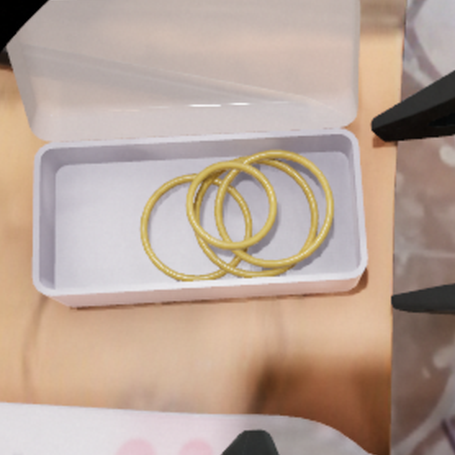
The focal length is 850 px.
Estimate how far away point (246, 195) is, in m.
0.234
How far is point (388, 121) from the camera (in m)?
0.227
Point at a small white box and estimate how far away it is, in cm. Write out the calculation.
Pixel: (202, 246)
Opposite edges: (49, 143), (349, 131)
Size in pixels = √((349 − 49)² + (143 − 131)²) = 300 px
Real size ≈ 7.8 cm
Distance from the camera = focal length × real size ÷ size in pixels = 850 × 7.8 ÷ 300 = 22.1 cm
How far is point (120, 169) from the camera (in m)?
0.235
